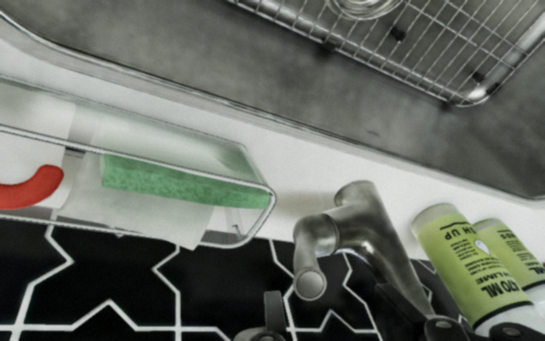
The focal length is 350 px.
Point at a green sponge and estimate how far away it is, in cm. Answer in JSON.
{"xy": [125, 170], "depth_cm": 19.0}
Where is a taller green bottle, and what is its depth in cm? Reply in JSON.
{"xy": [465, 253], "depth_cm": 36.8}
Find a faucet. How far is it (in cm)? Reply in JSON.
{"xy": [360, 223], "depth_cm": 30.8}
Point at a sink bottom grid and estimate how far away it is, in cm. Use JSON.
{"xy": [481, 78], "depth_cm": 58.5}
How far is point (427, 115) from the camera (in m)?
0.536
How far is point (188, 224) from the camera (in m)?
0.264
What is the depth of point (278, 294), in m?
0.150
